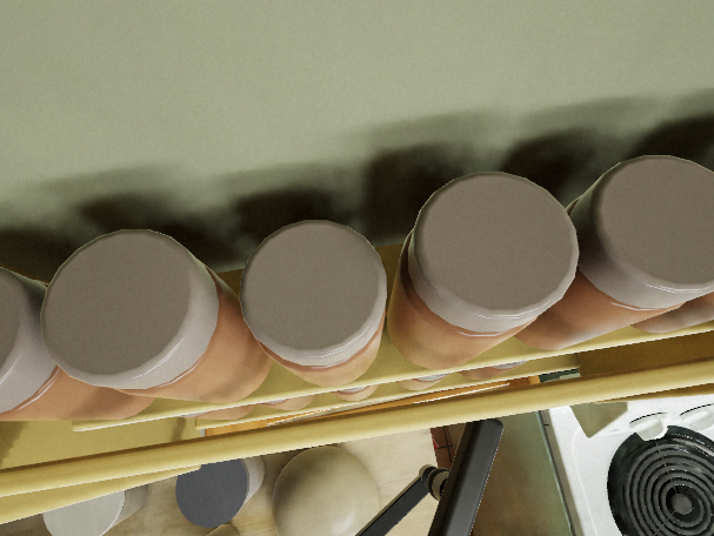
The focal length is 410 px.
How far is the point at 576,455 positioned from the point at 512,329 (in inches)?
31.19

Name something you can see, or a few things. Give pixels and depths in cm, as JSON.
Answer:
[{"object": "spice jar", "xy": [92, 354], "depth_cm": 9.3}, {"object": "stove knob", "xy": [648, 424], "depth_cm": 58.1}]

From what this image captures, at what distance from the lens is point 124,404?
15.0 cm

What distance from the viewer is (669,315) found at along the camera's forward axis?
0.526 feet

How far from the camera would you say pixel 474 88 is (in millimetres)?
111

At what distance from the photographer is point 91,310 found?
0.317 feet

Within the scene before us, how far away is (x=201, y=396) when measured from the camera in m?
0.133

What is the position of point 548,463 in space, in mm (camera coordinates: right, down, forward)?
(361, 373, 776)

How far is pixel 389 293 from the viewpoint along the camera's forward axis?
0.637 feet

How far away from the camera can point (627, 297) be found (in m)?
0.112

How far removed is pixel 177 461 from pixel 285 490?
2.068 feet

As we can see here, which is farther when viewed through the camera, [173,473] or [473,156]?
[173,473]

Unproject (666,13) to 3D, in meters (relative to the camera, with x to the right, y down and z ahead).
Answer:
(0.070, -0.057, 0.099)

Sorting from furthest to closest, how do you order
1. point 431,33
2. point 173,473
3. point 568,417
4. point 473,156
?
point 568,417 > point 173,473 > point 473,156 > point 431,33

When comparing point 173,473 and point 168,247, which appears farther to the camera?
point 173,473

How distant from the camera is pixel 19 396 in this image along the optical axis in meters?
0.104

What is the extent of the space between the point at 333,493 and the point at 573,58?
2.282 ft

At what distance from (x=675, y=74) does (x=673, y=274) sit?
59 millimetres
